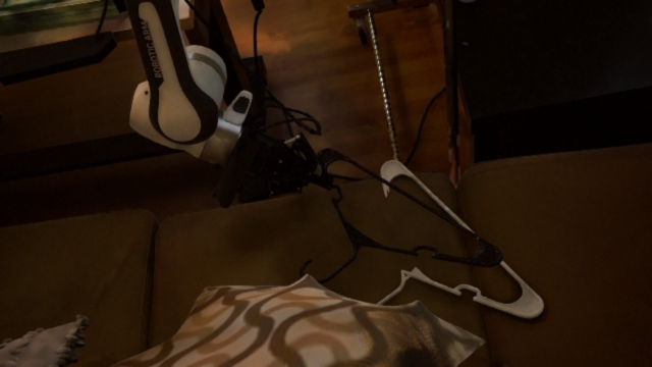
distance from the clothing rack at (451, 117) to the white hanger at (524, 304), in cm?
47 centimeters.
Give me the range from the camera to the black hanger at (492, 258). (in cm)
107 centimeters.
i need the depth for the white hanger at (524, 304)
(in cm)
110 centimeters.
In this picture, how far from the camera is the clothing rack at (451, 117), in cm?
144 centimeters.
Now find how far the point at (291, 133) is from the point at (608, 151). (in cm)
96 centimeters.
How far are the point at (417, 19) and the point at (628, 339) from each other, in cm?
137 centimeters.
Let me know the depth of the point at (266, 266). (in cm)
123 centimeters.
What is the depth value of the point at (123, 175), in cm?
202 centimeters.
